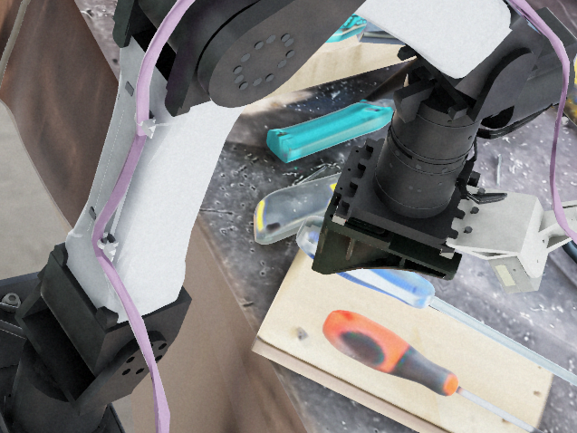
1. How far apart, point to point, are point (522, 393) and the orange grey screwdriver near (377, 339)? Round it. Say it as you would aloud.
thirteen centimetres
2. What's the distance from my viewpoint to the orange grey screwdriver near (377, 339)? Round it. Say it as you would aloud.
one hundred seven centimetres
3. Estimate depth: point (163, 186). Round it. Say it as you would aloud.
seventy-nine centimetres
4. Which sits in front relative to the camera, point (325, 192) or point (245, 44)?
point (245, 44)
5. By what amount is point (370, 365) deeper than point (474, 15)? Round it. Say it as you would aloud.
twenty-four centimetres
